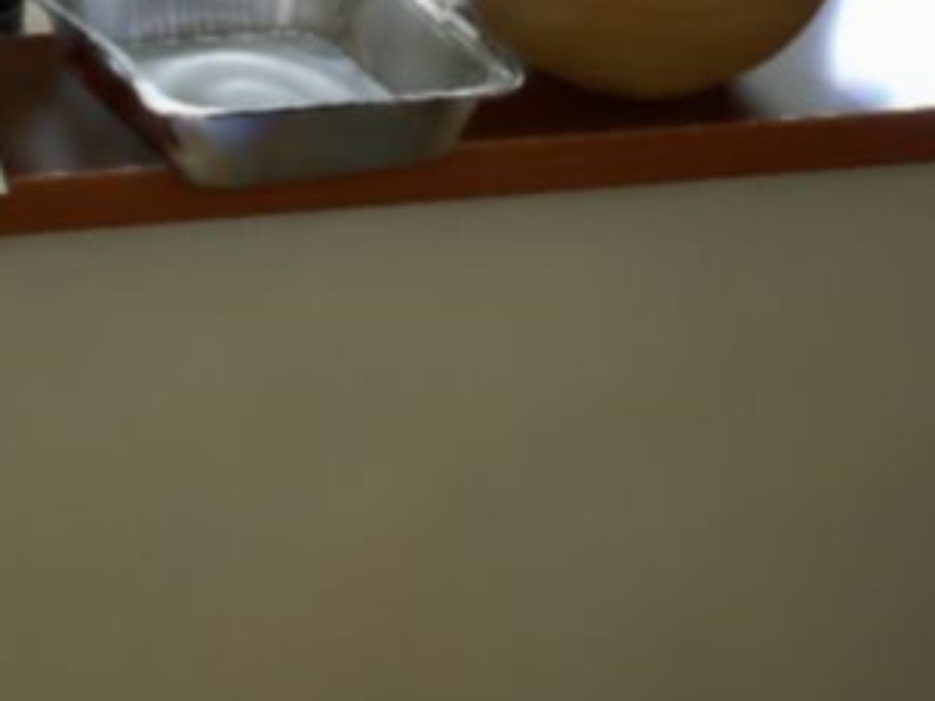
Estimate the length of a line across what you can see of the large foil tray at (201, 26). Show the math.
Physical size ~ 26.8 cm
Edge pixels: (73, 75), (469, 26)
Size in pixels = sqrt((469 - 73)**2 + (75 - 26)**2) = 399 px
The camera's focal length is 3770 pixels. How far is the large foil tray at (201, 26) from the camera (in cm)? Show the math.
Depth = focal length * physical size / size in pixels = 3770 * 26.8 / 399 = 253.2 cm
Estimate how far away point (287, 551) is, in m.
2.647
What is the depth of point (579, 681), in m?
2.762
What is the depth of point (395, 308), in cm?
258.7
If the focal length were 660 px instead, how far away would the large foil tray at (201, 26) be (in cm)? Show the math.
Depth = focal length * physical size / size in pixels = 660 * 26.8 / 399 = 44.3 cm
